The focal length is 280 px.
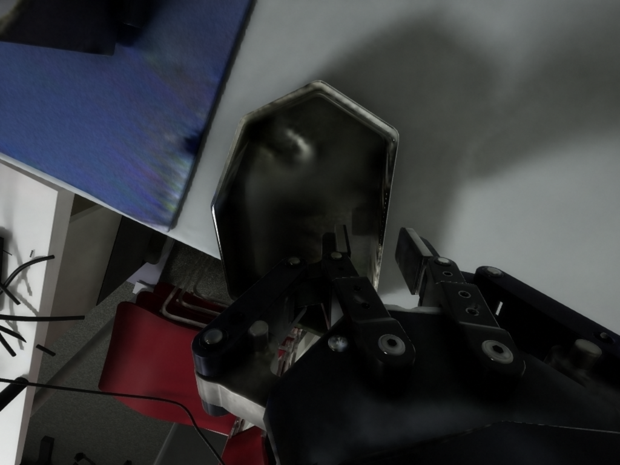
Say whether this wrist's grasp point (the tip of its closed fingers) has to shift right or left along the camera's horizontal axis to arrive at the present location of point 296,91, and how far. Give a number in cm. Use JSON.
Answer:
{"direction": "left", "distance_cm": 4.2}

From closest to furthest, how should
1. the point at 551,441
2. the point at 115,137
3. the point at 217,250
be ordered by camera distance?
the point at 551,441
the point at 115,137
the point at 217,250

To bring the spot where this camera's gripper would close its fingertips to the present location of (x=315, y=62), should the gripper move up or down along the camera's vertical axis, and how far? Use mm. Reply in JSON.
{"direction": "up", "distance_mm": 110}

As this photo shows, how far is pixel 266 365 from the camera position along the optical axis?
0.08 m

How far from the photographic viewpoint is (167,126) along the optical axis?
0.619 feet

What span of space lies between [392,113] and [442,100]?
31 mm

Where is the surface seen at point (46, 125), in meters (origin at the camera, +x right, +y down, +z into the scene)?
(-0.183, -0.074, 0.193)

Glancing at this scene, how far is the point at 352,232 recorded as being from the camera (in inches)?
6.98

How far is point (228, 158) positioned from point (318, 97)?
58 millimetres

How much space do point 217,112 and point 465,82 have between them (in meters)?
0.16

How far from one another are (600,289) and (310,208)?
0.831ft

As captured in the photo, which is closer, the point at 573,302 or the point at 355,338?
the point at 355,338

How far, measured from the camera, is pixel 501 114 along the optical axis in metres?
0.18

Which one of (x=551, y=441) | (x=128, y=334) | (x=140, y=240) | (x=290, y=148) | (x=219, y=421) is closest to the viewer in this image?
(x=551, y=441)

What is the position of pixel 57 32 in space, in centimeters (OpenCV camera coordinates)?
(-11.6, -9.2, 12.8)

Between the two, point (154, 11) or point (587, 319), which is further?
point (154, 11)

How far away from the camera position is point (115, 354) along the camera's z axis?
0.85 metres

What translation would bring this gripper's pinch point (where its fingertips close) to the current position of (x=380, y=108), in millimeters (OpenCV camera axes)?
(10, -86, 13)

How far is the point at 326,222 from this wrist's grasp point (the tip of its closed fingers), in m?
0.03

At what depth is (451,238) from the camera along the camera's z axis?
0.22m

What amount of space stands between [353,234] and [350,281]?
84 millimetres

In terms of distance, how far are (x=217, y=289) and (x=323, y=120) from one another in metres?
1.37

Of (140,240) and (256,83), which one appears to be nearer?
(256,83)

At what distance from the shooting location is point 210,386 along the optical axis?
2.98 inches

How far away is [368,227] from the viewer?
0.572ft

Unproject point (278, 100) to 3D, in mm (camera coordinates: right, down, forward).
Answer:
(-15, -64, 135)

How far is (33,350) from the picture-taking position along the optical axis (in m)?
0.53
